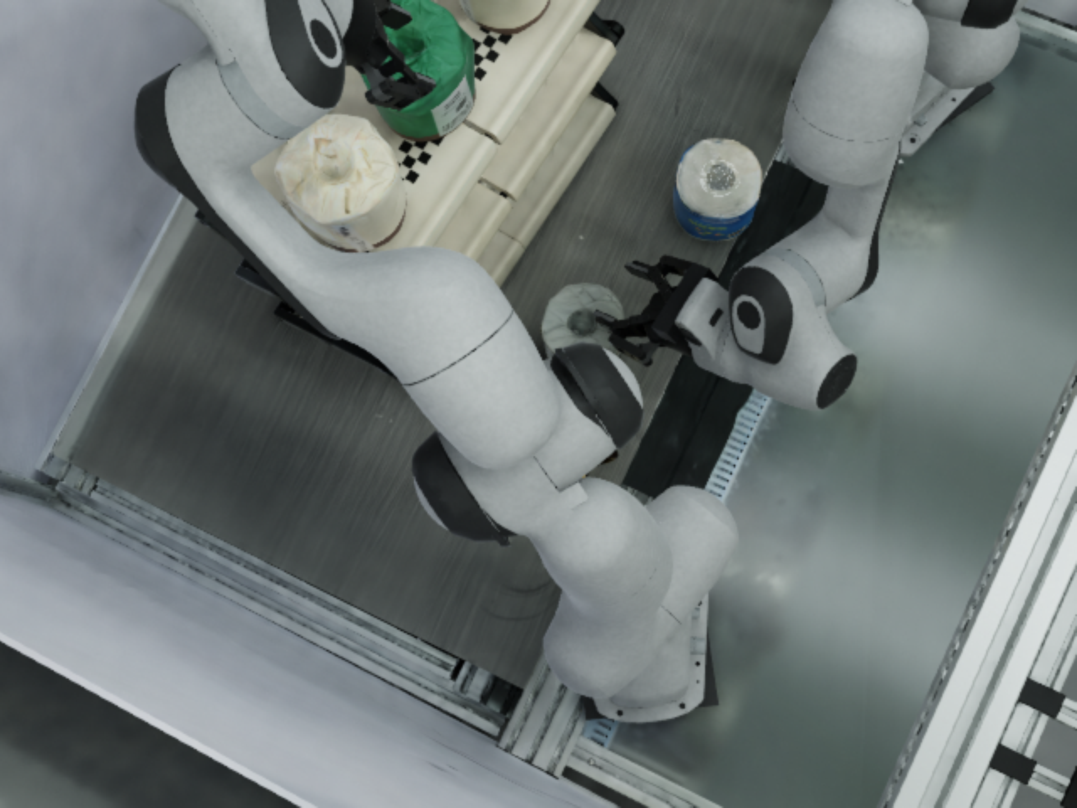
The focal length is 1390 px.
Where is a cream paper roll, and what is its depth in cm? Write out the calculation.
Pixel: (344, 179)
Edge pixels: (299, 218), (393, 152)
Size in the image = √((393 - 299)² + (218 - 152)²) = 115 px
Physical size ≈ 11.7 cm
Depth = focal length × physical size / size in the image = 1390 × 11.7 / 115 = 141.4 cm
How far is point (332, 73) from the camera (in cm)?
106.1
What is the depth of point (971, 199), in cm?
187.2
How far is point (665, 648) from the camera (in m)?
1.705
